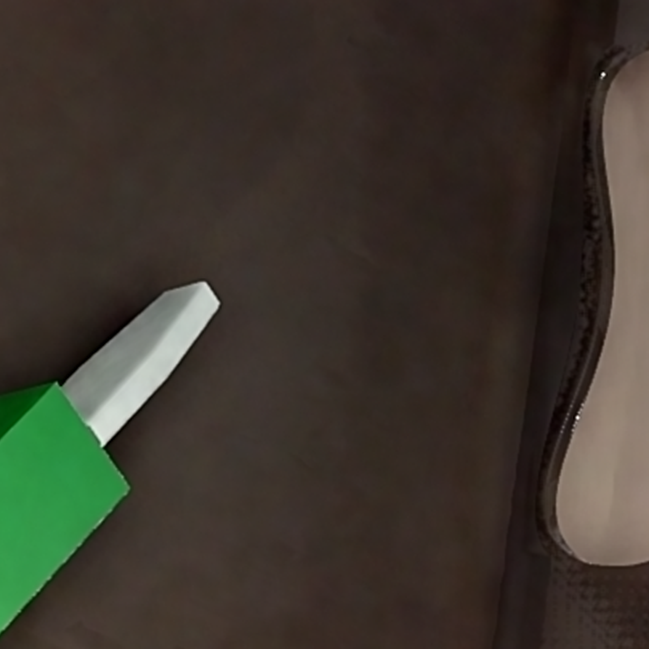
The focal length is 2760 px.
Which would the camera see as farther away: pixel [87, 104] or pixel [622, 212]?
Pixel [622, 212].
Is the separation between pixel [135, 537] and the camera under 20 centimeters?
No.
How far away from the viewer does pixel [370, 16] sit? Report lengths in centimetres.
38.6 centimeters.
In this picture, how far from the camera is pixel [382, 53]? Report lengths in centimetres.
38.7 centimeters.
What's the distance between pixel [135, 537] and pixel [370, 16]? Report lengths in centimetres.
8.8 centimeters.
